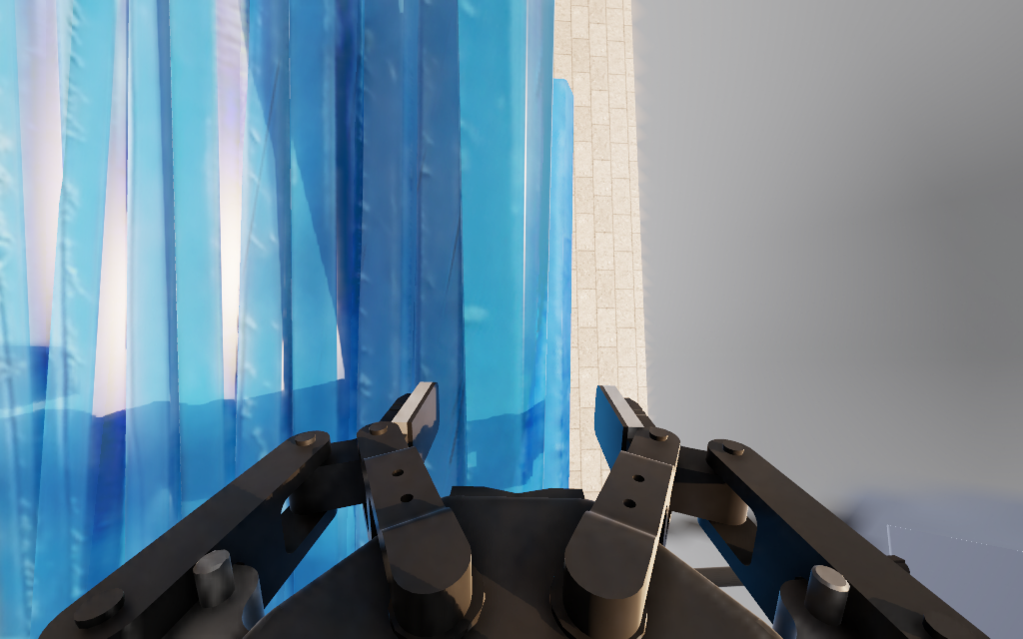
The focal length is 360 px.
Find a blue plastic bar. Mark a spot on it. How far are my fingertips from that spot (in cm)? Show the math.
Where the fingertips would meet: at (517, 406), depth ≈ 15.1 cm
Blue plastic bar: at (514, 379), depth ≈ 13.4 cm
Forward = object depth - fingertip depth = 13.4 - 15.1 = -1.7 cm
Right of the fingertips ≈ -0.1 cm
Down from the fingertips ≈ -1.4 cm
Distance = sqrt(forward^2 + right^2 + down^2) = sqrt((-1.7)^2 + (-0.1)^2 + (-1.4)^2) = 2.2 cm
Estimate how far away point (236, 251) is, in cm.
18.4
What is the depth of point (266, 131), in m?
0.186
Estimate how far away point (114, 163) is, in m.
0.188
